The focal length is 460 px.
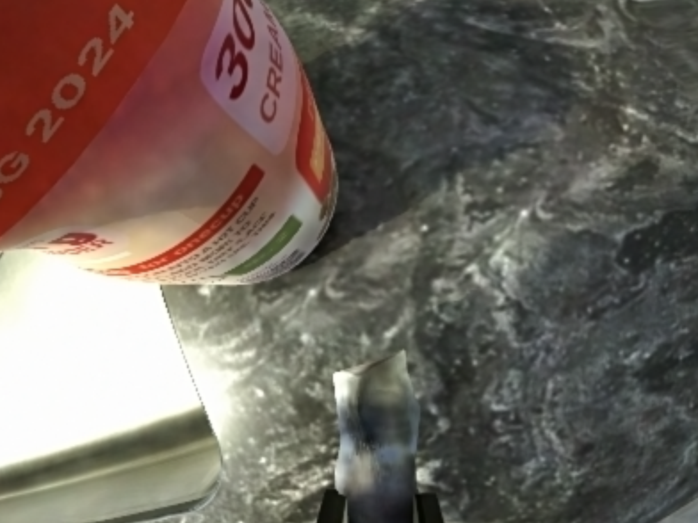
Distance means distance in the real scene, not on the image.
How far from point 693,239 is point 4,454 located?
21.89 inches

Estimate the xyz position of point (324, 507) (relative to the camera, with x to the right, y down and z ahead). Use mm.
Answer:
(-7, 63, 108)

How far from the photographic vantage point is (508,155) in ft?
0.573

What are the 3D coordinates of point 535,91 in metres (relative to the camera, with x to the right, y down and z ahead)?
(0.077, -0.073, 0.175)

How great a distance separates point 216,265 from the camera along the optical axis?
101 millimetres

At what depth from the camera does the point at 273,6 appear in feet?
0.615

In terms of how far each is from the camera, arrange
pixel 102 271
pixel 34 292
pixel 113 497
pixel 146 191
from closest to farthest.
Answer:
1. pixel 146 191
2. pixel 102 271
3. pixel 113 497
4. pixel 34 292

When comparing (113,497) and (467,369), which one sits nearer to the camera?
(467,369)

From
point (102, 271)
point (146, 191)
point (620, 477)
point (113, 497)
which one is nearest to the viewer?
point (146, 191)

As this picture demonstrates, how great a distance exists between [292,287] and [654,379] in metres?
0.157

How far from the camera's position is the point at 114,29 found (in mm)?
31

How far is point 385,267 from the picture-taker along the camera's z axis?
0.175 metres

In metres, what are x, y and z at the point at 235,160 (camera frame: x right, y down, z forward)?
(-0.019, -0.017, 0.075)

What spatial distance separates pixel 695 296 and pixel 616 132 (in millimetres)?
81

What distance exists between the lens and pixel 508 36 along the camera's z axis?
0.584 feet

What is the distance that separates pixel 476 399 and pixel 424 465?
3.4 centimetres

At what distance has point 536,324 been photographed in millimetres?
169

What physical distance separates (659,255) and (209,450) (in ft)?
0.896

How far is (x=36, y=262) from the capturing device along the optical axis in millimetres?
349

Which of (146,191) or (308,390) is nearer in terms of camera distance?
(146,191)

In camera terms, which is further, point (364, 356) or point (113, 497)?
point (113, 497)

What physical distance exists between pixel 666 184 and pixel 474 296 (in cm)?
10.3

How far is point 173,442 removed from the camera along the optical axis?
1.012 feet
